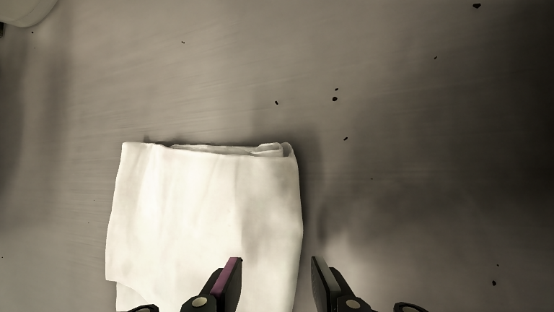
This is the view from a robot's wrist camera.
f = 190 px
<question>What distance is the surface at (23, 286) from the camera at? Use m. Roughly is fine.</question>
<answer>0.27</answer>
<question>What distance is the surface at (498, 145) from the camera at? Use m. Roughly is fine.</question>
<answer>0.11</answer>
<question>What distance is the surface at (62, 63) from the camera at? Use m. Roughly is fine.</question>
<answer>0.28</answer>
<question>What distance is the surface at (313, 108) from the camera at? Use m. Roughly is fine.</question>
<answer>0.15</answer>
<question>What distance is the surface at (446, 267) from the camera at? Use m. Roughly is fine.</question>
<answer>0.11</answer>
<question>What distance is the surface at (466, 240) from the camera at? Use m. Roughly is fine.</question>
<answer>0.11</answer>
